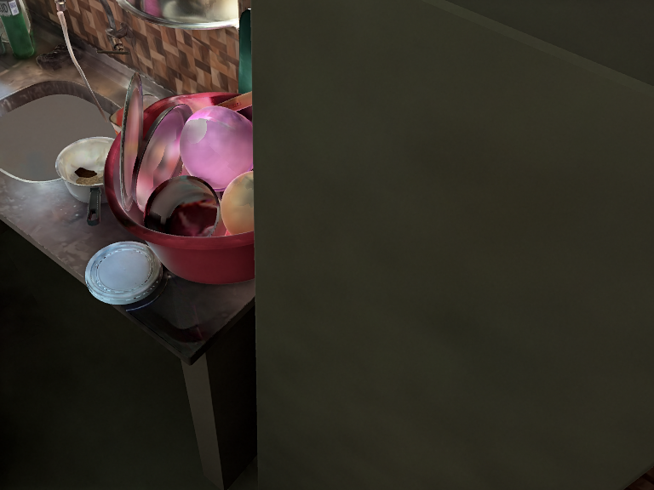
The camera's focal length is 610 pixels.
which nearer the round plastic lid at pixel [138, 271] vs the spot at pixel [345, 68]: the spot at pixel [345, 68]
estimated depth of the large metal pot lid at pixel [129, 119]: 115.1 cm
est. distance the sink basin at pixel [16, 100] to the round plastic lid at pixel [138, 271]: 75.4 cm
farther from lens, the spot at pixel [290, 144] or the metal tap at pixel [116, 34]: the metal tap at pixel [116, 34]
the sink basin at pixel [16, 100] distance from viewpoint: 167.8 cm
range to the green detergent bottle at pixel [14, 37]: 171.4 cm
